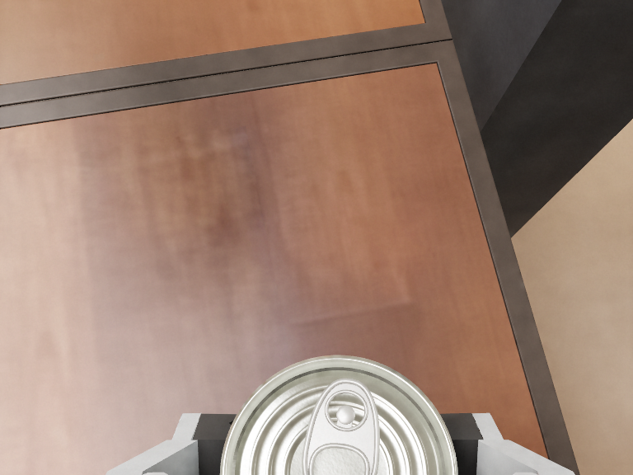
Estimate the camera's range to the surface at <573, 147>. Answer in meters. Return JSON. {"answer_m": 0.65}
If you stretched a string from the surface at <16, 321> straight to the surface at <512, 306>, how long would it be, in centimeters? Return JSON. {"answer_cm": 21}
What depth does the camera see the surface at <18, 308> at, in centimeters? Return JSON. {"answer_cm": 31}
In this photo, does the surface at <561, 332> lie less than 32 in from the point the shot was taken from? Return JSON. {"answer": false}
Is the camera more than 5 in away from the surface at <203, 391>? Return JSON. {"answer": true}
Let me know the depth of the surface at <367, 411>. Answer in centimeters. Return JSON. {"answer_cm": 17}
